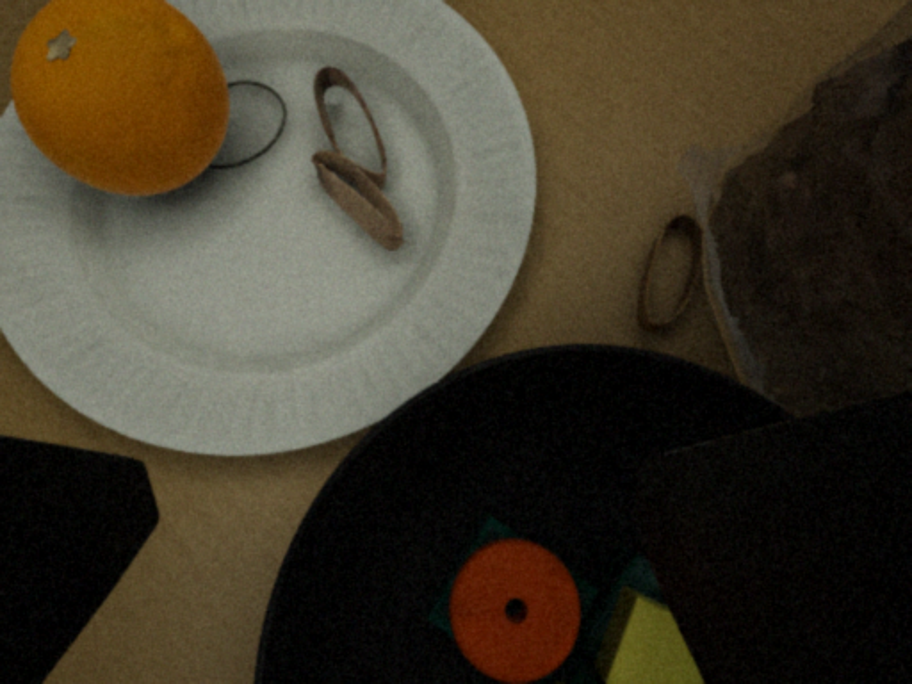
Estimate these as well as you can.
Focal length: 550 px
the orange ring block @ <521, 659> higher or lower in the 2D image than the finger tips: lower
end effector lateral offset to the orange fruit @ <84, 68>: left: 11.5cm
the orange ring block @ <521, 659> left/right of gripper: right
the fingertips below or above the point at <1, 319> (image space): below
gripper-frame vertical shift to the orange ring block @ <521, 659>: down: 9.2cm
